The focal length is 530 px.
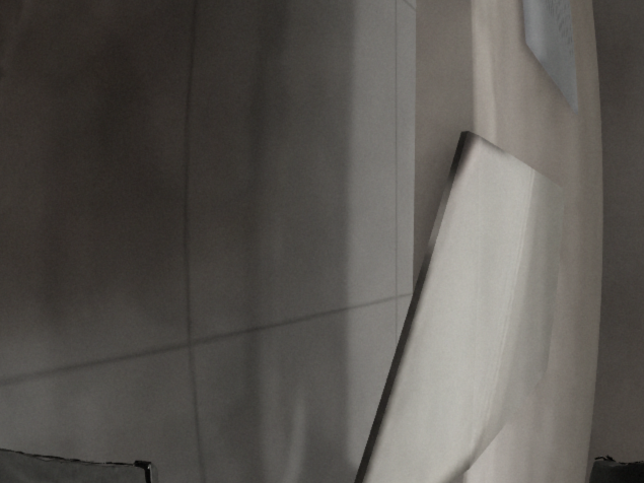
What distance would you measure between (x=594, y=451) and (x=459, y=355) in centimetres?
51.5

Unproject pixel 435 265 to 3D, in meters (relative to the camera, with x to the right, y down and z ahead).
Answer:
(0.020, 0.004, 0.092)

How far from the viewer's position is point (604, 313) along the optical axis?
1.609 feet

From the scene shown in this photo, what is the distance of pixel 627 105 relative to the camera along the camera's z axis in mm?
477

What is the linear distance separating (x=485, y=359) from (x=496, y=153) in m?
0.047

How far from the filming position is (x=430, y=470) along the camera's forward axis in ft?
0.302

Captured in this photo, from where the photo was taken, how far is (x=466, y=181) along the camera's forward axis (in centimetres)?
10.0

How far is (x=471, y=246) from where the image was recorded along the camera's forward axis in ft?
0.336

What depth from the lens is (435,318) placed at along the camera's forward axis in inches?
3.63

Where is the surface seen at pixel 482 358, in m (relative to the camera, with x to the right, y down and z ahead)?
(0.035, 0.026, 0.109)

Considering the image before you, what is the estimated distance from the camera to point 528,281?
0.149 metres

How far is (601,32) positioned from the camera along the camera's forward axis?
19.29 inches

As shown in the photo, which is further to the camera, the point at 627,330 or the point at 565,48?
the point at 627,330

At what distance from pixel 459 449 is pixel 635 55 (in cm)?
53.7

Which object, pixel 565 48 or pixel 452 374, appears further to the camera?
pixel 565 48

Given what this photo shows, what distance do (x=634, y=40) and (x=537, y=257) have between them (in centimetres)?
46.5

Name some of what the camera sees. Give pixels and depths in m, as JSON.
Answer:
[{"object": "white printed paper", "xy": [554, 18], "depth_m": 0.205}]
